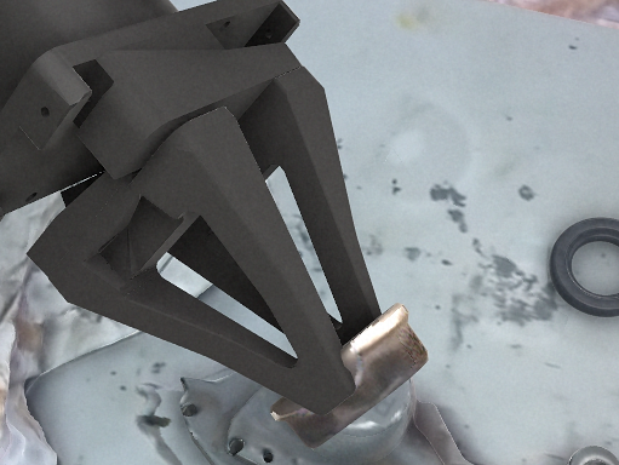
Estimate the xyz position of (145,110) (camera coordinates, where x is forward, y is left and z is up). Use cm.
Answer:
(24.9, 3.7, 2.7)

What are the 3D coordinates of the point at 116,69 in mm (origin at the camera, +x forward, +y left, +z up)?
(251, 43, 37)

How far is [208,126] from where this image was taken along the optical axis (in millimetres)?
258

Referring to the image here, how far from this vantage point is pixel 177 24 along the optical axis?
27.9 centimetres

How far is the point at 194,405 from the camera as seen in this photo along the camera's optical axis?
44.5cm

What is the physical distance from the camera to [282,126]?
0.29 m

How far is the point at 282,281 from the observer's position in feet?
0.88

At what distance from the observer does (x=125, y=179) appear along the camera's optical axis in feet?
0.87

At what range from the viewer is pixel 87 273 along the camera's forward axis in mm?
281

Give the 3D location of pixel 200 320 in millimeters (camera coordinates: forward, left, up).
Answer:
(286, 28, -23)

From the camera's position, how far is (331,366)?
275 millimetres

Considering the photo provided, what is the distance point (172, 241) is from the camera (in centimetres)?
28.6
